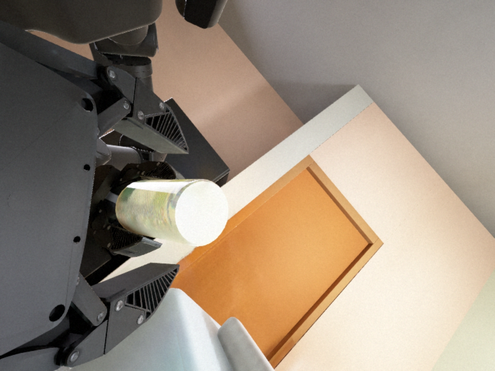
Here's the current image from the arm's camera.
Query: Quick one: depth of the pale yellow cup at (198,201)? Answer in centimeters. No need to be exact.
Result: Maybe 16 centimeters.
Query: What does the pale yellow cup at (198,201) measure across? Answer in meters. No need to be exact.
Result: About 0.05 meters, judging by the image.
